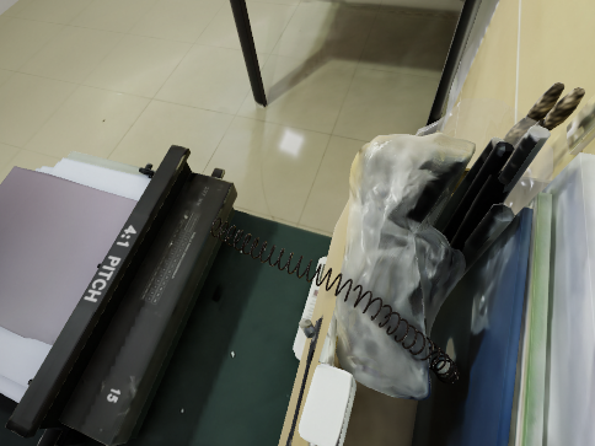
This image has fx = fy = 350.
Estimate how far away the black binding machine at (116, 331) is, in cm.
41.6
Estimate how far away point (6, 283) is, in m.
0.489
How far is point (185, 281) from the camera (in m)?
0.458
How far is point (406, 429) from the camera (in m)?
0.357
